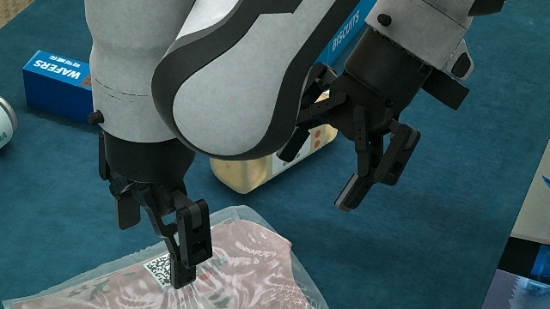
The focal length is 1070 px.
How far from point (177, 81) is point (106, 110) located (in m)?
0.150

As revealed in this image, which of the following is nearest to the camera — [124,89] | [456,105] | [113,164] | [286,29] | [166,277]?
[286,29]

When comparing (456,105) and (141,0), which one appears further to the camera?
(456,105)

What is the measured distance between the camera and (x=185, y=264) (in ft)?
2.915

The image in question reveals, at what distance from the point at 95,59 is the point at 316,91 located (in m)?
0.329

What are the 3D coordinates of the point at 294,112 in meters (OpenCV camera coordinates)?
(0.013, -0.027, 0.702)

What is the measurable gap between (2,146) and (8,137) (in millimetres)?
12

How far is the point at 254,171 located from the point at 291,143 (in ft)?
0.285

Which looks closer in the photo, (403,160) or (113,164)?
(113,164)

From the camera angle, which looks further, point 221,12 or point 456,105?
point 456,105

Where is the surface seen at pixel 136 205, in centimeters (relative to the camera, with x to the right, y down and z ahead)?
(-12.8, 4.7, 98.5)

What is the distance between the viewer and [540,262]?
1721mm

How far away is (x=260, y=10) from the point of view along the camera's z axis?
2.160 feet

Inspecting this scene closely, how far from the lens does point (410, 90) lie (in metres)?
1.020

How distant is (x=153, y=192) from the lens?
2.932ft

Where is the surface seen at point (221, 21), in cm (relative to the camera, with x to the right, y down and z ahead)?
(-3.4, -8.5, 68.1)

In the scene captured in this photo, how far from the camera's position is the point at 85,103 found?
1247 millimetres

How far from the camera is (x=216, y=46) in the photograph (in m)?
0.677

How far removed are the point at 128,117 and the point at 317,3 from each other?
22.6 centimetres

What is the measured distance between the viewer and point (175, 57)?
2.273ft

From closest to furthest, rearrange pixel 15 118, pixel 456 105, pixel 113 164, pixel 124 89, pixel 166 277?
pixel 124 89
pixel 113 164
pixel 166 277
pixel 456 105
pixel 15 118

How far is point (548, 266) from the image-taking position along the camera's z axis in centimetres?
171.4

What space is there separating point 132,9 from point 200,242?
0.229m
